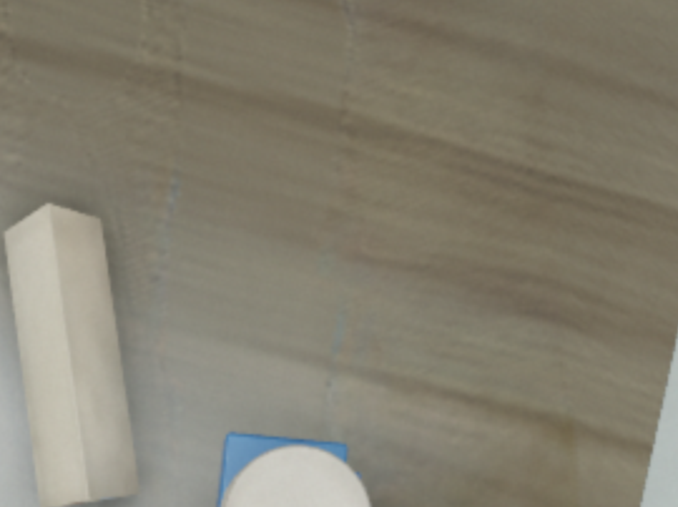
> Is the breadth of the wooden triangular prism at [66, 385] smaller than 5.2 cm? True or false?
true
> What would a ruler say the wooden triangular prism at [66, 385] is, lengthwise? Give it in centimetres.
about 7.6 cm
